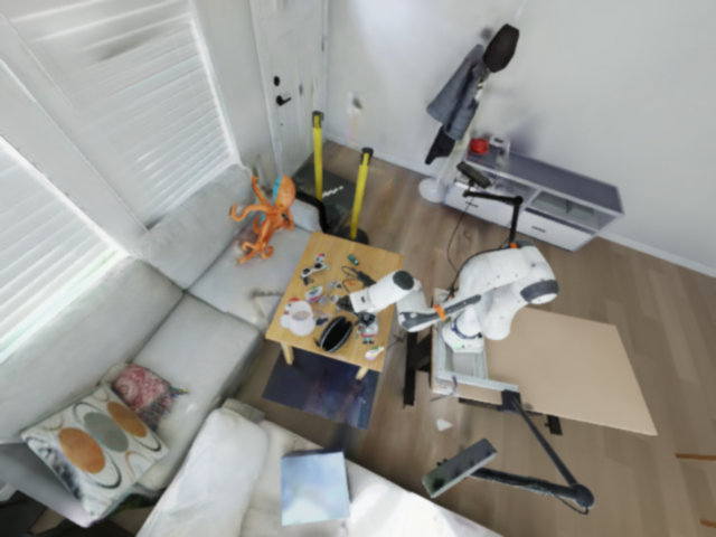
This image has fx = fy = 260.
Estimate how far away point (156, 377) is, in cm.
138.9
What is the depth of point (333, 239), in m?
1.399
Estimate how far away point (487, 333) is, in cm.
106.7
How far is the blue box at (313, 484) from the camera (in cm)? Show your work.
Physical span: about 30.5 cm
Edges: (280, 489), (346, 481)
Apparent span = sqrt((346 - 280)^2 + (489 - 481)^2) = 66 px
Distance = focal length * physical span / apparent span = 260 * 30.5 / 66 = 120.2 cm
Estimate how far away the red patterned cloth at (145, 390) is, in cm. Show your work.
Physical span: about 38.4 cm
Edges: (114, 366), (171, 411)
Apparent span = sqrt((171 - 114)^2 + (411 - 366)^2) = 73 px
Distance = focal length * physical span / apparent span = 260 * 38.4 / 73 = 136.8 cm
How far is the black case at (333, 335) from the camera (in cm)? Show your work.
Physical span: about 15.9 cm
Edges: (322, 347), (348, 321)
Apparent span = sqrt((348 - 322)^2 + (347 - 321)^2) = 37 px
Distance = focal length * physical span / apparent span = 260 * 15.9 / 37 = 111.7 cm
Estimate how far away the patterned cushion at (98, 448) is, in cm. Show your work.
Physical span: about 48.7 cm
Edges: (59, 406), (132, 485)
Apparent span = sqrt((132 - 59)^2 + (485 - 406)^2) = 108 px
Distance = focal length * physical span / apparent span = 260 * 48.7 / 108 = 117.2 cm
